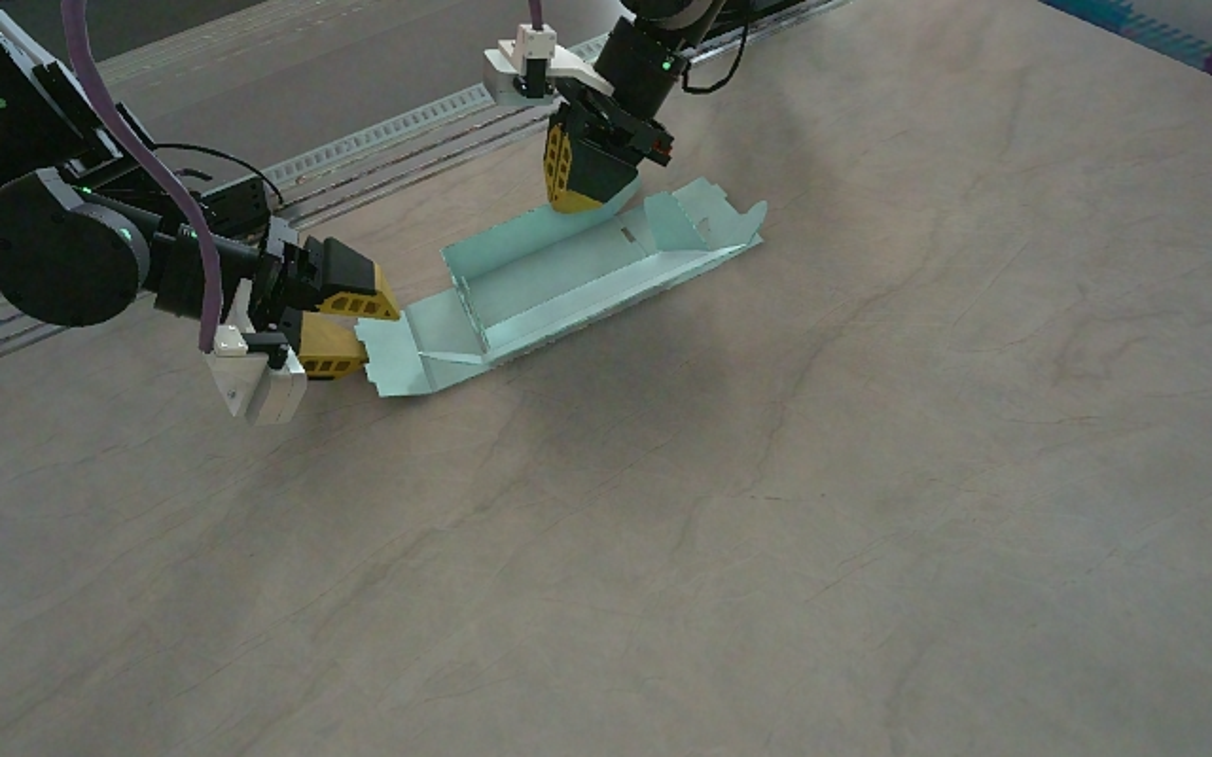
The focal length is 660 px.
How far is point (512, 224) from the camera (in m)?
0.524
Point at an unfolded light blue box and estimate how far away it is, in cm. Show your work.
Location: (538, 256)
Opposite edges: (367, 353), (726, 193)
Apparent span = sqrt((726 - 367)^2 + (353 - 193)^2) = 393 px
Real span: about 31.5 cm
Depth = focal length * real span / apparent span = 660 * 31.5 / 393 = 52.9 cm
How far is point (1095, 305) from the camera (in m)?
0.431
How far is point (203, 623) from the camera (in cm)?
40.3
